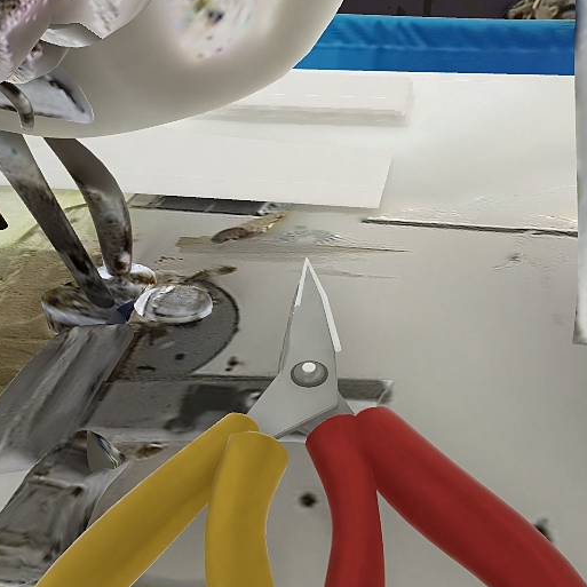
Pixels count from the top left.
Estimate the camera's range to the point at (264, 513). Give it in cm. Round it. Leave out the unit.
11
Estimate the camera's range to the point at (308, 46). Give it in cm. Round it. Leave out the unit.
14
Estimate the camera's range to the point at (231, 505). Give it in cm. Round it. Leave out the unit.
11
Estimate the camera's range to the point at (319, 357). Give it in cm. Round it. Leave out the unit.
15
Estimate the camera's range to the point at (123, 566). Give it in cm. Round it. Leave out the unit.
10
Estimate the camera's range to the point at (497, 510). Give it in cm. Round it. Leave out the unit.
10
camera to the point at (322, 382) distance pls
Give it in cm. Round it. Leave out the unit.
14
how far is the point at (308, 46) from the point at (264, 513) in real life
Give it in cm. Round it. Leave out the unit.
11
